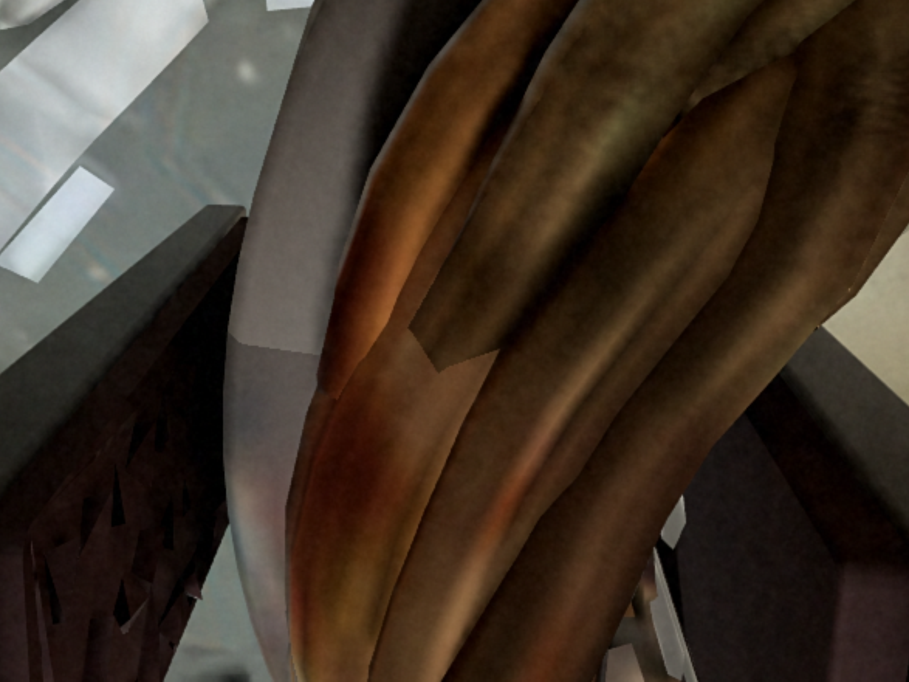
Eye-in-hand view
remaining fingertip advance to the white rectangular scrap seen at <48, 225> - 13.4 cm.
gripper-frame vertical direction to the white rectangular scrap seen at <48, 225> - Down.
